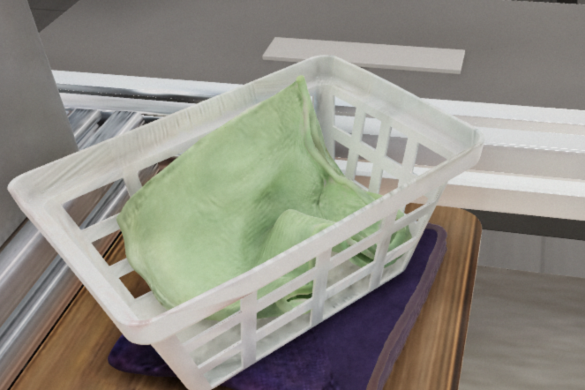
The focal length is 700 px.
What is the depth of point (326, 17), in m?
0.839
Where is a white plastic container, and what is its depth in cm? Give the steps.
Location: (78, 173)
Edges: (207, 99), (337, 311)
Size in the image = sqrt((337 - 207)^2 + (311 - 99)^2) = 249 px
Actual size ≈ 10.2 cm
Distance = focal length * actual size / size in the image = 700 * 10.2 / 249 = 28.7 cm
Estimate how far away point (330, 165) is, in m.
0.307
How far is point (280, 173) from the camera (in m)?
0.296
